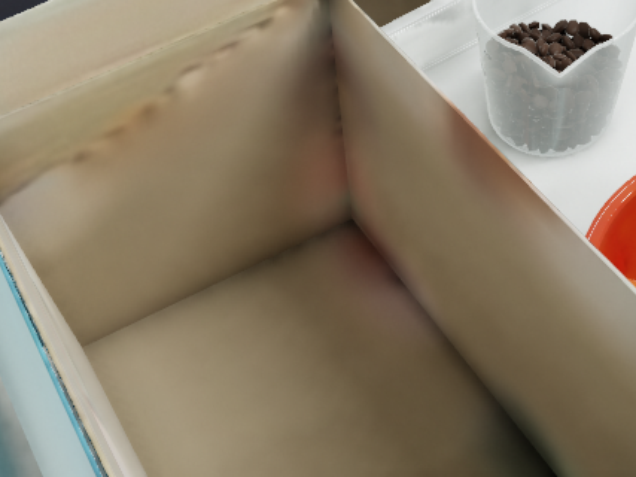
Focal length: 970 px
The vector from the translucent measuring cup at pixel (554,106) to the spot at (469,307) has a length of 12.8 centimetres.
The spot at (200,176) has a depth from the camera of 41.7 centimetres.
Looking through the camera, the translucent measuring cup at pixel (554,106) is about 47.8 centimetres away.
The spot at (449,127) is at a depth of 33.9 centimetres.
The estimated depth of the spot at (440,413) from the camera is 43.2 centimetres.
